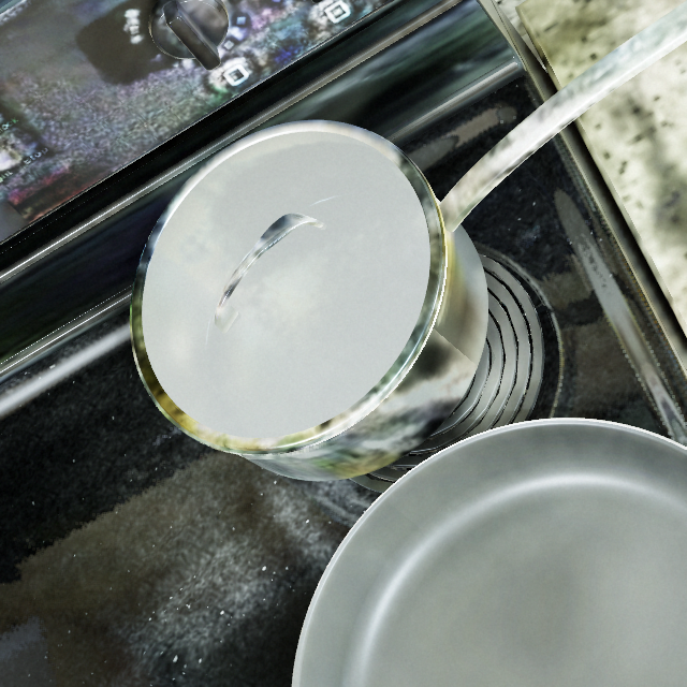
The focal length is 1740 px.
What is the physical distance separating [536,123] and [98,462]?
0.417m

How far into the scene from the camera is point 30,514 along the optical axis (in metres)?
1.231

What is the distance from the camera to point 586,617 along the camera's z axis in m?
1.013

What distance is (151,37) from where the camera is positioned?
101.9 centimetres

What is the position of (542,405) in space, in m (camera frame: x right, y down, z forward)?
(0.125, 0.039, 1.092)

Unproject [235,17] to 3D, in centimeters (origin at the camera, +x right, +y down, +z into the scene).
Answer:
(-6.4, -19.3, 103.0)

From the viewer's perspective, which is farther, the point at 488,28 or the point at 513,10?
the point at 513,10

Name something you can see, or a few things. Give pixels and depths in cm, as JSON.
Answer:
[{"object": "steel pot", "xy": [457, 334], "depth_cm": 105.6}]

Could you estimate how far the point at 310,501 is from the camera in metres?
1.137

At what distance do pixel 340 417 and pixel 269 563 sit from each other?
0.527 feet

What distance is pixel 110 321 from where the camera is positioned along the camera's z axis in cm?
124.7

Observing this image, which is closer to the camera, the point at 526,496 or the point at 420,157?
the point at 526,496

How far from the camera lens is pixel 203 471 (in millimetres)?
1180

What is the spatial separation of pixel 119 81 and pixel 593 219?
0.310 m

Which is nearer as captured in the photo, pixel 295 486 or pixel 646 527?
pixel 646 527

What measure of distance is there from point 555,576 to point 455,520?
0.074 m

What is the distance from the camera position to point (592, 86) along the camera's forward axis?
0.976 m

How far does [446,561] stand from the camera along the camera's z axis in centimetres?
106.3
